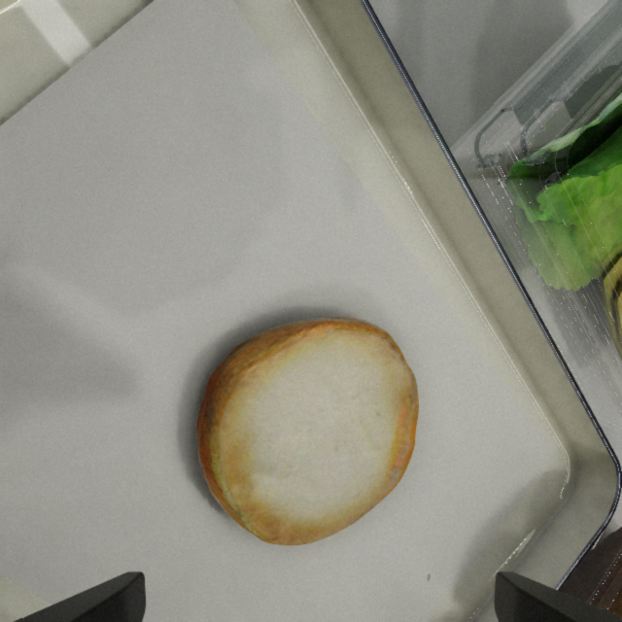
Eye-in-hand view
- Is the plain hamburger bun at (x=306, y=425) more in the foreground than the surface at (x=492, y=440)? (Y/N)
- Y
- Is the surface at (x=256, y=167) more in the foreground than the surface at (x=81, y=39)? (Y/N)
- N
- Is the cream baking tray at (x=397, y=155) more in the foreground than the surface at (x=178, y=52)? (Y/N)
- N
- Is the surface at (x=409, y=96) more in the foreground than the surface at (x=65, y=50)? (Y/N)
- N
